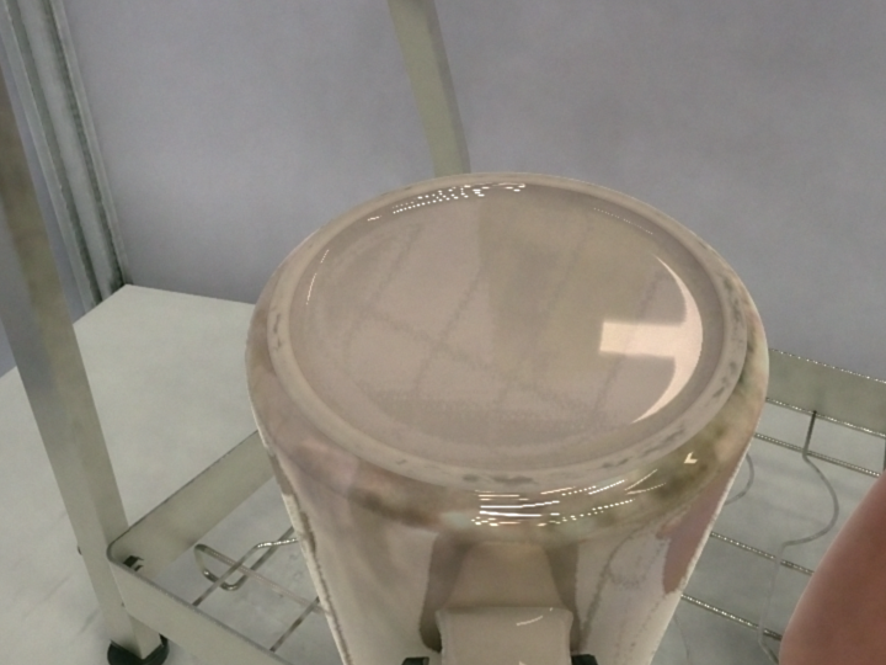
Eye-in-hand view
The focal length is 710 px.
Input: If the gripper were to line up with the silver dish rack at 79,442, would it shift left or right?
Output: left
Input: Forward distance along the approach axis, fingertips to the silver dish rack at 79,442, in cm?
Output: 10.2
